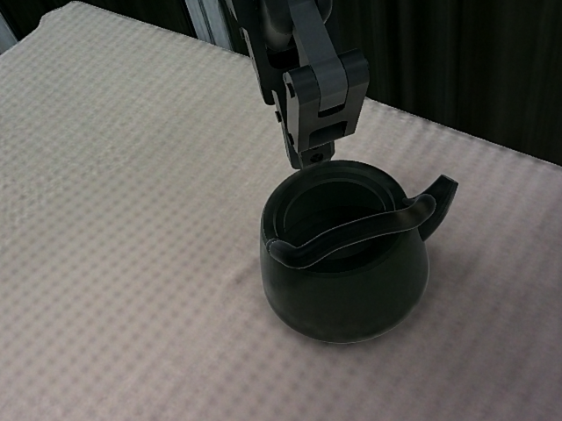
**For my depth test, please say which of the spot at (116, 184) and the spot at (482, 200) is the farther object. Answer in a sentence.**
That's the spot at (116, 184).

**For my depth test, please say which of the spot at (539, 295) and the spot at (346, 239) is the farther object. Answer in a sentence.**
That's the spot at (539, 295).

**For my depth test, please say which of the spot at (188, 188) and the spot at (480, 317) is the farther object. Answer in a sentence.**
That's the spot at (188, 188).

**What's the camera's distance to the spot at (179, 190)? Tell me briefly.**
Maybe 44.8 centimeters.

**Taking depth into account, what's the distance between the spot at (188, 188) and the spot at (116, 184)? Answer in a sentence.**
That's roughly 5.8 centimeters.

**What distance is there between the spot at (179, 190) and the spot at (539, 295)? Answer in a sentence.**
I get 24.6 centimeters.

